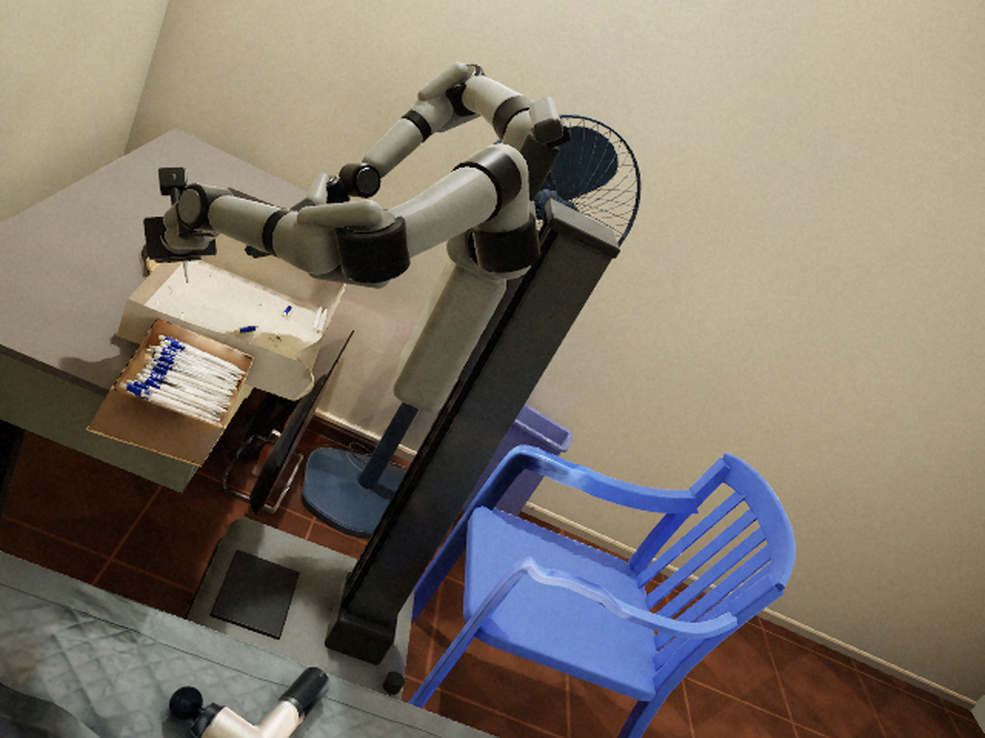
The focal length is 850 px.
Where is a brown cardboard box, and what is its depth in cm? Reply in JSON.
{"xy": [125, 411], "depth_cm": 123.6}
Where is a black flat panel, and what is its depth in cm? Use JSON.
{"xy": [265, 483], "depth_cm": 214.4}
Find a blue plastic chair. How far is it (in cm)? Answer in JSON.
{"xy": [534, 566], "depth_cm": 164.3}
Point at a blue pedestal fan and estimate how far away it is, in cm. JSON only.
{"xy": [351, 492], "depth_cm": 246.9}
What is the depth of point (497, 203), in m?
1.18
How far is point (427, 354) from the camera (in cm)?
144.8
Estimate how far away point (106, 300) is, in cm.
151.7
